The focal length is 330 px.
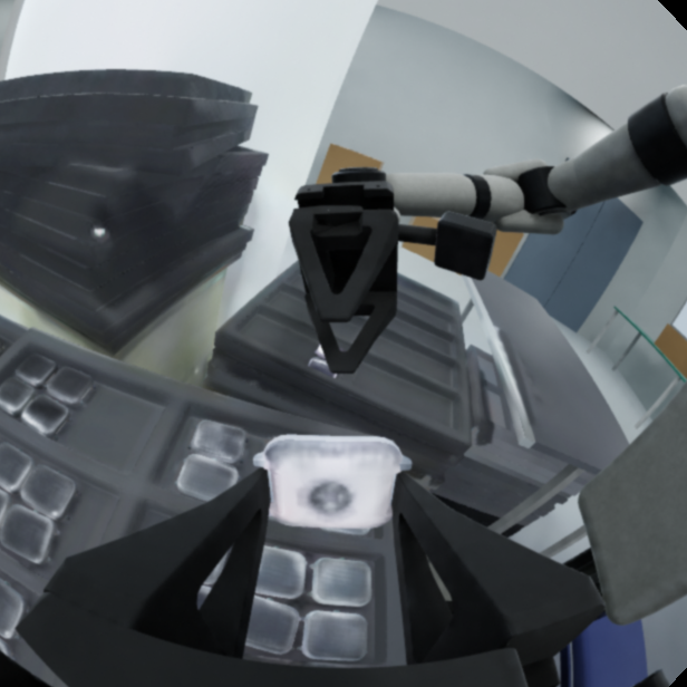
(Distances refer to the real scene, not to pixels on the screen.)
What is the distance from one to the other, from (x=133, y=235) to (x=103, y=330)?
120mm

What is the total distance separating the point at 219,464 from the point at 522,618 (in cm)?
25.3

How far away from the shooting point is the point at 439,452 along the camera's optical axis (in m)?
0.47

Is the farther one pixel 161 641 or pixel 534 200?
pixel 534 200

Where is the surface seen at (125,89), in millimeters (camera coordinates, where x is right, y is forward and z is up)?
(-211, 208, 254)

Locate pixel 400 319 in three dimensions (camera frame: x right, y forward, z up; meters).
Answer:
(0.127, 0.727, 0.053)

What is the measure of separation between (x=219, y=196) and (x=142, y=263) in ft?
0.63

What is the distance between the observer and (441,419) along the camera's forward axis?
0.51m

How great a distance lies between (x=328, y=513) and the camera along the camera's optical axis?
0.10 m

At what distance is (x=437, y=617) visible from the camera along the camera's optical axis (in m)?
0.07

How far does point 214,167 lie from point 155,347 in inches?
12.89

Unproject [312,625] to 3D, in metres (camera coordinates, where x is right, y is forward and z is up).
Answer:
(-0.018, 0.163, -0.186)

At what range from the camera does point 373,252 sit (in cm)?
17.6

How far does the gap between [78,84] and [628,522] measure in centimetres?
68.5

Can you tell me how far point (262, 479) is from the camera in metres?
0.10

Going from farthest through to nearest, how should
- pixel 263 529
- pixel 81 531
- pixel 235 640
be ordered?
pixel 81 531 > pixel 263 529 > pixel 235 640

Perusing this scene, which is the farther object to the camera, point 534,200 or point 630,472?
point 534,200

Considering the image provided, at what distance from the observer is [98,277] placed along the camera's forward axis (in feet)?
0.96

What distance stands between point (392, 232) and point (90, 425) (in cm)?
28.8

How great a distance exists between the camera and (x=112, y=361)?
268 millimetres

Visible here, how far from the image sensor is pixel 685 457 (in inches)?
6.35

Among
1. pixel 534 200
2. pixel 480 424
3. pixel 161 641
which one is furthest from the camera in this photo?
pixel 480 424

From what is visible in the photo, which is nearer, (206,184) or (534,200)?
(534,200)
